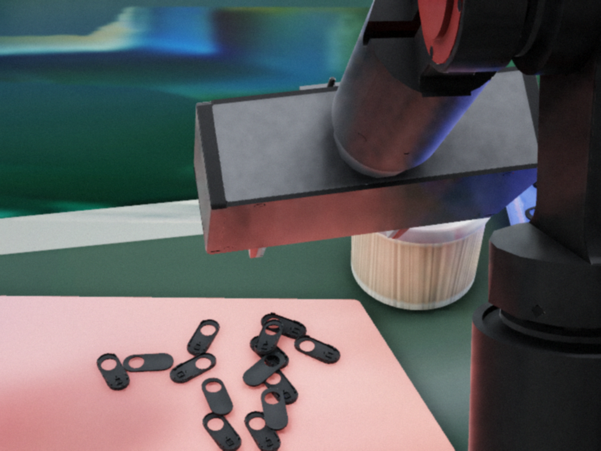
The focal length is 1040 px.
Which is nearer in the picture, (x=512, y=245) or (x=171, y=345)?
(x=512, y=245)

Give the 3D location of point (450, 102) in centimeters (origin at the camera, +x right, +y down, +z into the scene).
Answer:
(4.6, -3.7, 31.6)

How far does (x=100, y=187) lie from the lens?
0.832m

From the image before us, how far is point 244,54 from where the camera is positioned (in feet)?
3.221

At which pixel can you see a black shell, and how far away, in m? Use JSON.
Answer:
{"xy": [284, 386], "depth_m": 0.654}

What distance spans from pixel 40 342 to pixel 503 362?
45.2cm

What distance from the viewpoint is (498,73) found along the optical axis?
424mm

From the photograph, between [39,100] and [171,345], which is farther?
[39,100]

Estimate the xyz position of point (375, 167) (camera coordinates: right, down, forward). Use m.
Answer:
(0.028, -0.021, 0.384)

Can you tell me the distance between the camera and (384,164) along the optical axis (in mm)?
379

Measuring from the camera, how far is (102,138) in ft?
2.892

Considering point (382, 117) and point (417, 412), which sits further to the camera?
point (417, 412)

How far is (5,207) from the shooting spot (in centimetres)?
81.2

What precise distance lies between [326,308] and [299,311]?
1.9 cm

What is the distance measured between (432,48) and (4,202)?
1.944ft

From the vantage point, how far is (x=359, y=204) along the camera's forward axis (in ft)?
1.410

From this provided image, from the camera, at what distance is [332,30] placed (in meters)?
1.016

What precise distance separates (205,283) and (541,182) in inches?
17.91
